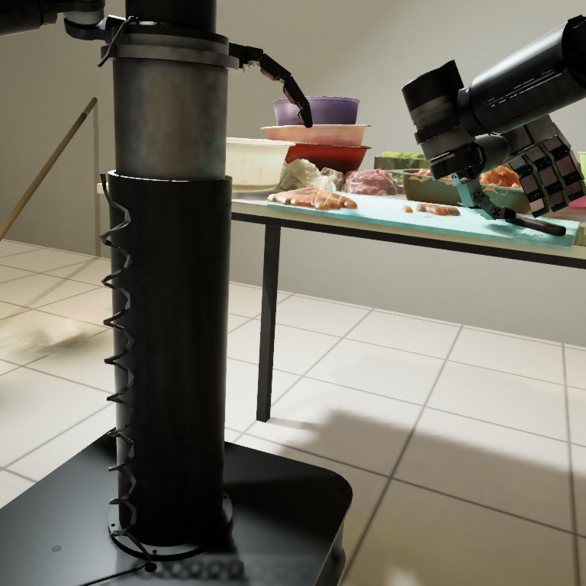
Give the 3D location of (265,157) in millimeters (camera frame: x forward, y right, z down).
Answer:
(1268, -61, -305)

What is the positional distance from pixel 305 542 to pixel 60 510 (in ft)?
1.354

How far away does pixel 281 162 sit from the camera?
52.81 inches

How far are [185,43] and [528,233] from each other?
594mm

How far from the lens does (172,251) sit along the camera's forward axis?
732mm

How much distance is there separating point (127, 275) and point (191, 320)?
0.338 ft

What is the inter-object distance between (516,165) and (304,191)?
38.6 cm

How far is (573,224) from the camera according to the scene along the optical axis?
1045 millimetres

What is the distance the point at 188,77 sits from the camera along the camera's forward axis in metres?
0.687

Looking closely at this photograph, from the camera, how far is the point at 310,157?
147.0 centimetres

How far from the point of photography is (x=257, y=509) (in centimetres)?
97.9

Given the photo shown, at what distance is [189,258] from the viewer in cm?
74.3

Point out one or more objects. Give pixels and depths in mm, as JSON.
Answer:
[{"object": "brown handled knife", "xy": [541, 226], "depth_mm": 928}]

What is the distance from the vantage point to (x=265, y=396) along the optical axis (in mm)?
2036

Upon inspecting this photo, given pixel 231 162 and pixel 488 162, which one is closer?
pixel 488 162

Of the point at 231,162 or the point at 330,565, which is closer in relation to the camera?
the point at 330,565

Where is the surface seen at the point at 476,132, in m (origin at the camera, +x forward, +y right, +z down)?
(0.681, 0.222, -0.194)
